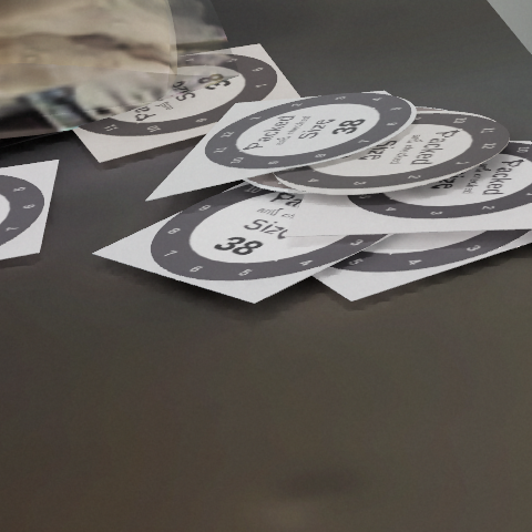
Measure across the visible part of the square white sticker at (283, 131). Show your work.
Real span ≈ 5.2 cm
Edge pixels: (189, 152), (412, 104)
Span in pixels = sqrt((412 - 189)^2 + (152 - 104)^2) = 228 px
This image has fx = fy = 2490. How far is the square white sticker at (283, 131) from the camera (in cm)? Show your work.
Depth = focal length * real span / span in pixels = 2490 * 5.2 / 228 = 56.8 cm
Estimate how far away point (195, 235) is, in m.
0.53
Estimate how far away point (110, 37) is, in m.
0.62
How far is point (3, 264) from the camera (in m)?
0.54
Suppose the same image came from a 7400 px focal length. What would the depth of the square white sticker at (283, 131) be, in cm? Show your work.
Depth = focal length * real span / span in pixels = 7400 * 5.2 / 228 = 168.8 cm
